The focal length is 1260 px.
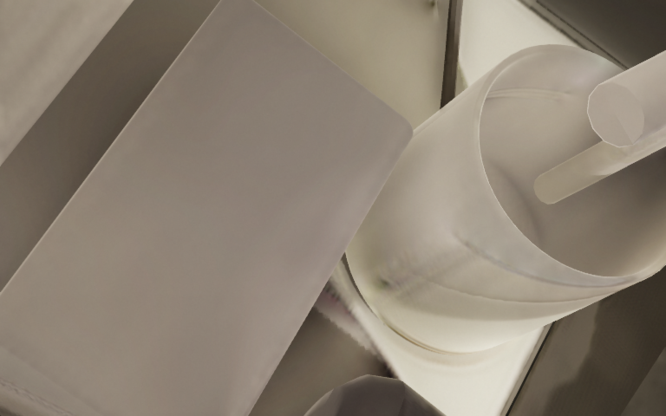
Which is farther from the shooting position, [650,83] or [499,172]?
[499,172]

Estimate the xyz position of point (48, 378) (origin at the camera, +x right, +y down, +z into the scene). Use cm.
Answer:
(-8.0, 4.8, 35.4)

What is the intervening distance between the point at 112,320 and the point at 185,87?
0.261 ft

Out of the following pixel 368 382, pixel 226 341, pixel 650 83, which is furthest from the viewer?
pixel 368 382

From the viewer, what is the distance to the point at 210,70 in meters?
0.402

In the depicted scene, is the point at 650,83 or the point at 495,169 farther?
the point at 495,169

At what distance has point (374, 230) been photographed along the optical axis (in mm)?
465

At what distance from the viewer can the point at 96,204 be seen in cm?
37.2

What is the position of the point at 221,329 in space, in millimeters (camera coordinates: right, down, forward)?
(-33, 36, 376)

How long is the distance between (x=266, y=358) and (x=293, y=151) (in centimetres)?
6.9

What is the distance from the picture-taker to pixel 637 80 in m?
0.250

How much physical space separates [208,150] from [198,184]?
0.012 m

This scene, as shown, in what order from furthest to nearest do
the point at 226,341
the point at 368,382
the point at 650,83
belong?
the point at 368,382 > the point at 226,341 > the point at 650,83

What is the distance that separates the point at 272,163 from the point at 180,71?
0.041 metres

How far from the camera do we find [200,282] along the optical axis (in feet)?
1.240

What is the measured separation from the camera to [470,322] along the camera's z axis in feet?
1.491

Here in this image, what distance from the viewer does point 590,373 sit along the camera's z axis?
0.517 m

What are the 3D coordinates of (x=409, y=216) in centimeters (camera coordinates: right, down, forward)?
(2.7, 0.3, 44.1)

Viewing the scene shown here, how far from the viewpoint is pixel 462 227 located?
1.363ft

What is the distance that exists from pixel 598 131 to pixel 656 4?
0.999ft

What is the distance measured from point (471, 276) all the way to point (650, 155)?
84 millimetres

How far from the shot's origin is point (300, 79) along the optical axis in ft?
1.362

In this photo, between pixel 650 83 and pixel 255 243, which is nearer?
pixel 650 83
